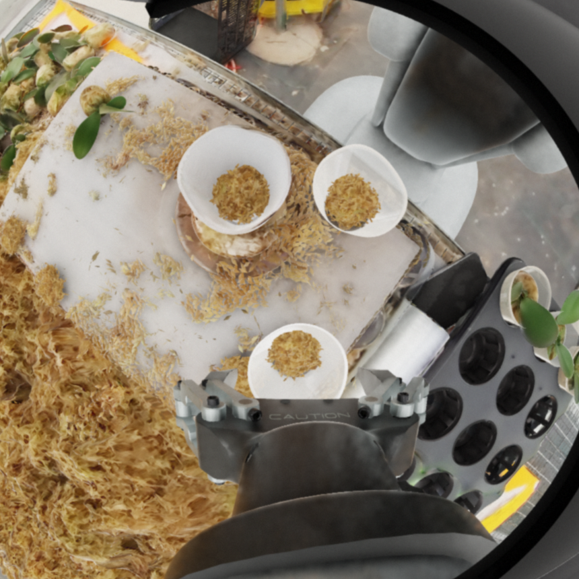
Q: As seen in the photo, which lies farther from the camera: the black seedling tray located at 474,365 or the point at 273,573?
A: black seedling tray located at 474,365
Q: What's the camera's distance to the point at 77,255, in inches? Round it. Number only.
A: 12
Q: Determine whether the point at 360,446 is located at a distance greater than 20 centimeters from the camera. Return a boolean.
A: False
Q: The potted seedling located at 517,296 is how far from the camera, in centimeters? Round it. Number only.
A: 30
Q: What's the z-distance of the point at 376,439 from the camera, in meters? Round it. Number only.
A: 0.10
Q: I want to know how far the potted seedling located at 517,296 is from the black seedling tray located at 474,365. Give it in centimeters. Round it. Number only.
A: 12
